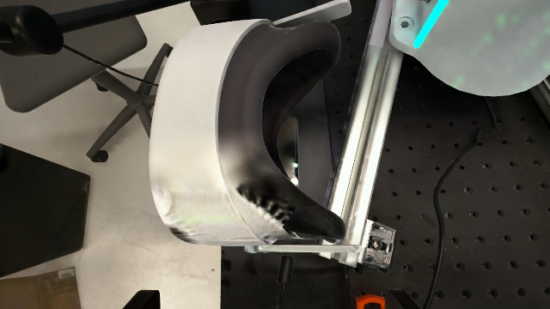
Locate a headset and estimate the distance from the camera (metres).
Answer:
[198,155], 0.144 metres

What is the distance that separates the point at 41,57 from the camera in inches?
26.59

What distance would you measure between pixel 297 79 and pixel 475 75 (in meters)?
0.17

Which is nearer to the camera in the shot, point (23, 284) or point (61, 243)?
point (23, 284)

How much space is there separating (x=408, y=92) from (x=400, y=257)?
192 millimetres

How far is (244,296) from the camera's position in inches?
10.79

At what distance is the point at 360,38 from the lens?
0.32 metres

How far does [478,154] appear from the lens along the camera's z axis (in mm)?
275

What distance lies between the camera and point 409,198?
27.1 cm

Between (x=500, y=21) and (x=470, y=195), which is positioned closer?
(x=500, y=21)

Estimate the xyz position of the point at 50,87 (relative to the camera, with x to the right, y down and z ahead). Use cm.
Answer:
(-60.7, -18.2, 66.5)

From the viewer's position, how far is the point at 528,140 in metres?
0.28

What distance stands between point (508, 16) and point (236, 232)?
0.24 metres

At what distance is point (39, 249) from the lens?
840 millimetres

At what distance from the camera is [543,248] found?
248 millimetres

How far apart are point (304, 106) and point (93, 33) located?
0.70 meters

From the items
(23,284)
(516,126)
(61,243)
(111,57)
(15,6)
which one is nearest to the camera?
(15,6)

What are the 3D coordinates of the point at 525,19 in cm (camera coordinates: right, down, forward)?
(17.8, -9.6, 17.5)
